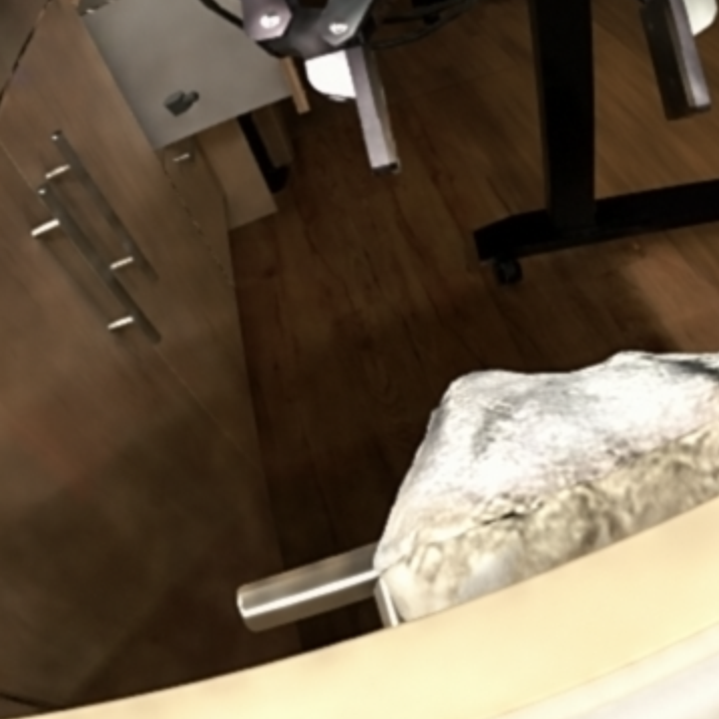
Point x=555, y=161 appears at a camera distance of 98 centimeters.
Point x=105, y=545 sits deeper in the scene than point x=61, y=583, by 7 centimeters.
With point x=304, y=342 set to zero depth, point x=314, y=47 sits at -105 centimeters.
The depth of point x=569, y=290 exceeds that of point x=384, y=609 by 99 centimeters.
